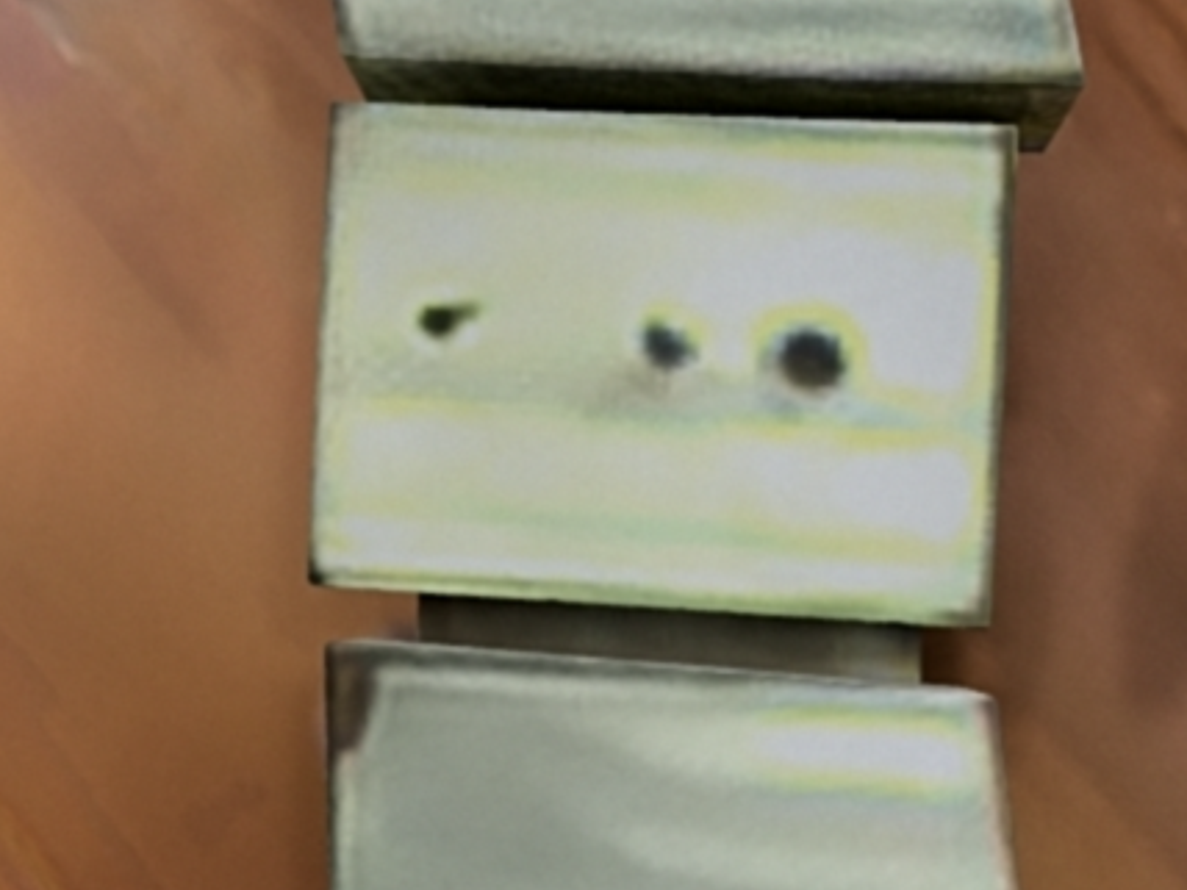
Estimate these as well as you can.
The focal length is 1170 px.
camera to the small pale wooden block at 497,275 distance pls
(in inches) No need to be exact. Answer: Around 4 inches.
In this image, is the small pale wooden block at 497,275 narrower than 1.4 inches? Answer: no
